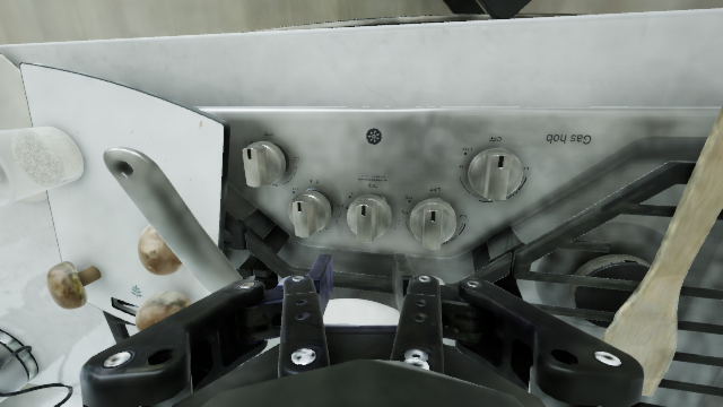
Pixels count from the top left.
Q1. Camera-to-stove knob seen at (365,216) range in centimetres? Number only.
A1. 28.2

Q2. Where along the depth axis is the pot seen at (208,257), counting from the camera in centimetres? Number only.
A2. 18.7

Q3. What's the range from the camera to the spot at (594,273) in centimetres? Number only.
A3. 29.8

Q4. Need to know if the spot at (412,403) is further from the camera than the hob grate seen at (627,205).
A4. No

Q5. Give me the range from the camera to the spot at (177,7). [centimetres] Number only.
A5. 121.8

Q6. How far off is the spot at (399,33) from whoever took this picture in centimetres? Number only.
A6. 26.7

